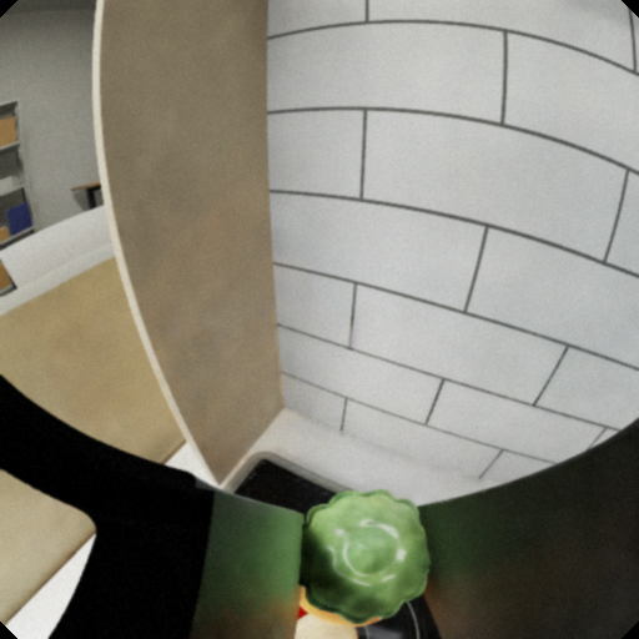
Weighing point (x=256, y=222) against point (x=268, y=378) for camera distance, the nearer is point (x=256, y=222).
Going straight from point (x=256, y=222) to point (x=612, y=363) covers 6.8 in.
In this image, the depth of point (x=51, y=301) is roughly 3.4 in.
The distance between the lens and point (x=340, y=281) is 5.4 in.
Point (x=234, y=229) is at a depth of 4.6 in.
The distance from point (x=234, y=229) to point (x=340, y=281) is 2.1 in.
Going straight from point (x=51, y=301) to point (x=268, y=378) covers 5.0 in.
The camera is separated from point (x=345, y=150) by 4.1 in.
